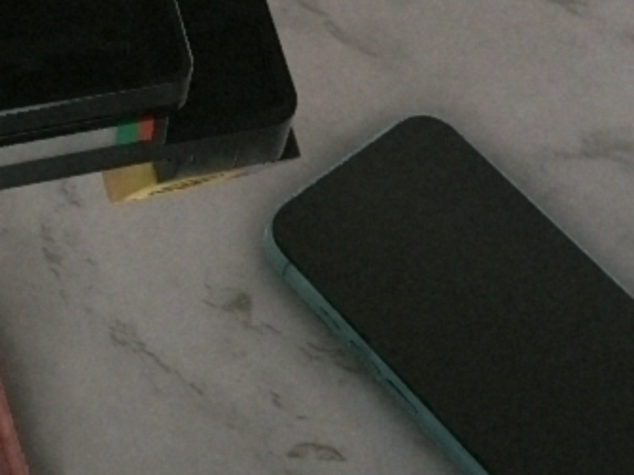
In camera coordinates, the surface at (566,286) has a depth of 37.7 centimetres.
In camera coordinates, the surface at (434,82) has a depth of 41.9 centimetres.
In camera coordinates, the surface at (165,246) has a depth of 37.0 centimetres.
